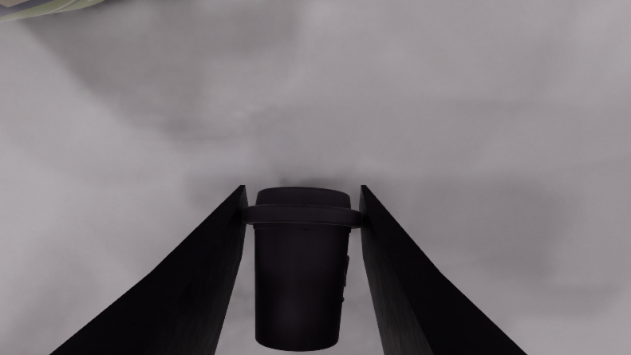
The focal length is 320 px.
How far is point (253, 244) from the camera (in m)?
0.140
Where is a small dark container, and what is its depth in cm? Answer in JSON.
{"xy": [297, 274], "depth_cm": 8.4}
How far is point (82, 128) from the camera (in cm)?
11.9
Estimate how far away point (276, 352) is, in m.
0.167
